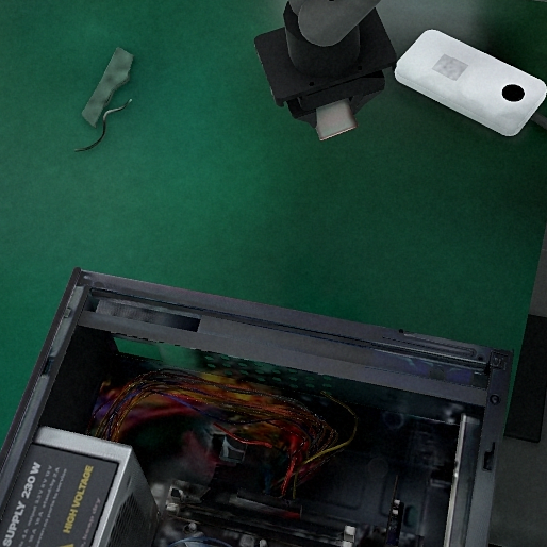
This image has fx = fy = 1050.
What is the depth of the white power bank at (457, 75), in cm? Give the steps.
Actual size: about 14.9 cm
Edge pixels: (407, 50), (533, 113)
Size in the image = sqrt((533 - 407)^2 + (113 - 50)^2) = 141 px
Distance from the camera = focal length * actual size / size in the image = 1050 * 14.9 / 141 = 111.0 cm
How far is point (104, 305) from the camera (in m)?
0.855
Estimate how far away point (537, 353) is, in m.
1.537
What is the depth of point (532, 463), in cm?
145.8
